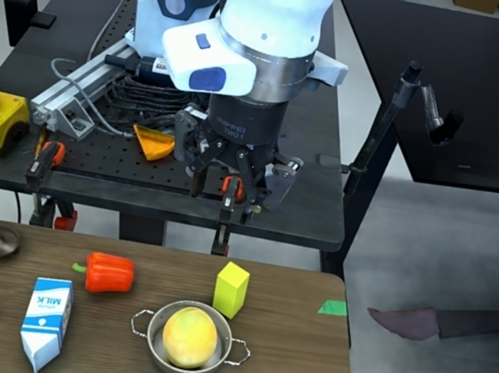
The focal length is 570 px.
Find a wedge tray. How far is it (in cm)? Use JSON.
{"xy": [152, 143], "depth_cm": 88.4}
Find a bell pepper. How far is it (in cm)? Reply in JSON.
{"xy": [101, 274], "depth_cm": 69.1}
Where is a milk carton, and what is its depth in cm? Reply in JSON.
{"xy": [53, 319], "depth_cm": 63.6}
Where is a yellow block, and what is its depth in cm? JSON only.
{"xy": [227, 279], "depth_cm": 69.4}
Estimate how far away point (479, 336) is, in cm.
170.8
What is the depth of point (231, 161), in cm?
59.3
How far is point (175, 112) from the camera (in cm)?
88.5
